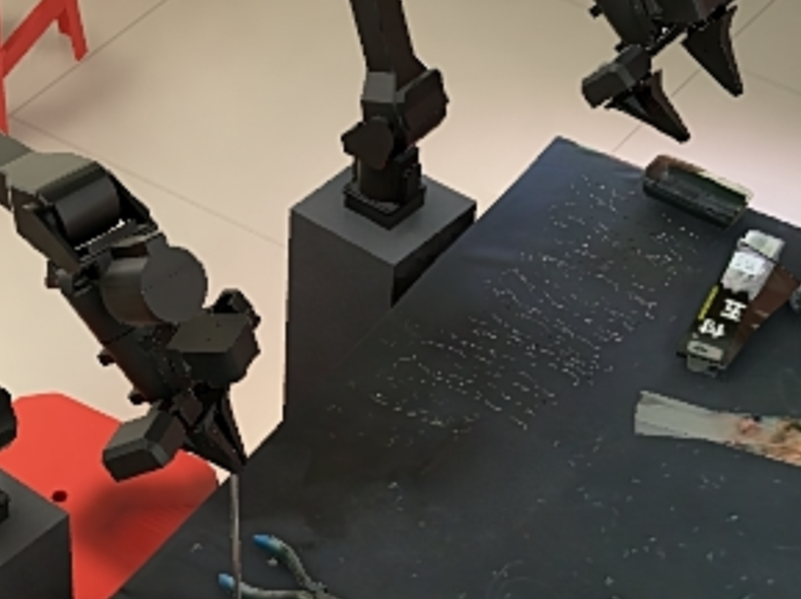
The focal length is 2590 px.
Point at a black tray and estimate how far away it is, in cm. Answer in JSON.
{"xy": [702, 198], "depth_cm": 272.4}
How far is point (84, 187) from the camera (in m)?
1.942
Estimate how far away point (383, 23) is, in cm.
255.2
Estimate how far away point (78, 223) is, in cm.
193.9
